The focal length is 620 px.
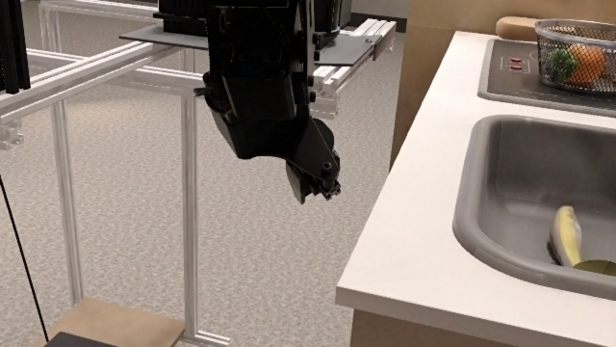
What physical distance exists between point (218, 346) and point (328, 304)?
1.079ft

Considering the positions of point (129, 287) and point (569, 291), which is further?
point (129, 287)

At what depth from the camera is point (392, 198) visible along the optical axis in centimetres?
35.6

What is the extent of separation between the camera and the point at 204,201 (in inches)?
71.99

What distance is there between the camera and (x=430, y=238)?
1.036ft

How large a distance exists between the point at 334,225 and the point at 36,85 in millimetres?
1308

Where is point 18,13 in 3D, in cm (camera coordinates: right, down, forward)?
(-21.2, -11.8, 45.8)

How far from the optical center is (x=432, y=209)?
1.135 ft

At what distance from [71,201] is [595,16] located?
2.973 feet

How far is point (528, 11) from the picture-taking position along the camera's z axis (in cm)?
81.7

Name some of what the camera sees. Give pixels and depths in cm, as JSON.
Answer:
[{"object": "silver mesh basket", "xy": [577, 88], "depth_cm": 56.5}]

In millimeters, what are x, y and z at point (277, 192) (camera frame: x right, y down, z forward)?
(-93, 58, 1919)

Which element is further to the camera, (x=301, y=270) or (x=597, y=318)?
(x=301, y=270)

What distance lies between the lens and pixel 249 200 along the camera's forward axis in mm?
1853

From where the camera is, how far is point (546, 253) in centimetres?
43.6

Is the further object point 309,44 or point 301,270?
point 301,270

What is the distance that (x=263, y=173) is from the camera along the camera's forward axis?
6.709 ft

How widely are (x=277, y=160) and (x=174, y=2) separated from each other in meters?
1.486
